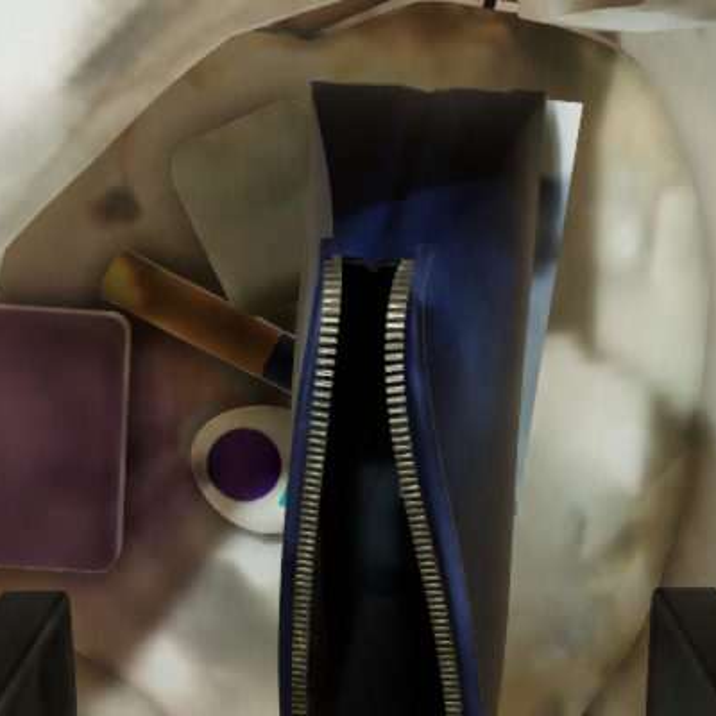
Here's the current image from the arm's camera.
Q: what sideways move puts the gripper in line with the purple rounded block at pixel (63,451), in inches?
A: left by 3 inches
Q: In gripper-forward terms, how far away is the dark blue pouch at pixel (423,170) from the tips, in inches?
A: 4 inches
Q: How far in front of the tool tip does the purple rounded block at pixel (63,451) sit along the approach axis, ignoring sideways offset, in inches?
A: 8 inches
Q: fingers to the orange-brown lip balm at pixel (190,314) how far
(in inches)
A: 9 inches
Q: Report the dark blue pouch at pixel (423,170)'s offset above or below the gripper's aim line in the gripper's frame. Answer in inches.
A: up by 2 inches
